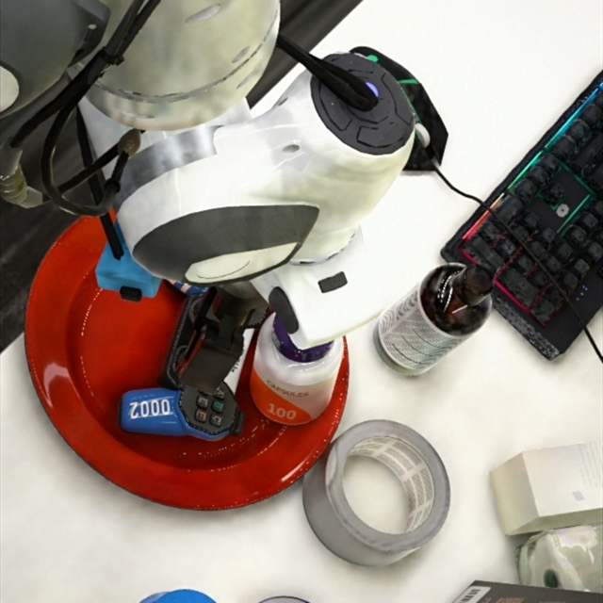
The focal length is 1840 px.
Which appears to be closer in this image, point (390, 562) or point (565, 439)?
point (390, 562)

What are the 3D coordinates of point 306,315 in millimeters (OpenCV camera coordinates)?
(3, 9, 1159)

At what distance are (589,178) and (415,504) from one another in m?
0.35

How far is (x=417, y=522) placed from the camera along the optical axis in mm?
1398

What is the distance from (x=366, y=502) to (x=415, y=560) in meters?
0.06

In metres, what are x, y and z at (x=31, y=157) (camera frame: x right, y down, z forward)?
(-0.332, -0.177, 2.257)

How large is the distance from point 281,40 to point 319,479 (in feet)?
1.43

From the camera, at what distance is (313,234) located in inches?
44.14

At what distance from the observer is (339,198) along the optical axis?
1076mm

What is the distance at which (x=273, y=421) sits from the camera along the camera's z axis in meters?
1.41

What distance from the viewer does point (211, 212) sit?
103.5 cm

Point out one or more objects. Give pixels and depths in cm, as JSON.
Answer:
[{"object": "grey duct tape roll", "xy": [326, 515], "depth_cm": 136.7}, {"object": "dark bottle", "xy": [422, 329], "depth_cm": 140.8}]

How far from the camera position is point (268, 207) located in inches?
41.38

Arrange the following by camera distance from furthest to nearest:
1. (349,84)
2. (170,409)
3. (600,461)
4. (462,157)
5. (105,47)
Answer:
(462,157) > (600,461) > (170,409) > (349,84) > (105,47)

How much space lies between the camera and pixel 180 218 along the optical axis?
3.396ft

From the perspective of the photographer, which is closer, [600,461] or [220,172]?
[220,172]

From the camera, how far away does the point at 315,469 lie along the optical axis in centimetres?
138.8

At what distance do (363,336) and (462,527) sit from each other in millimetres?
171
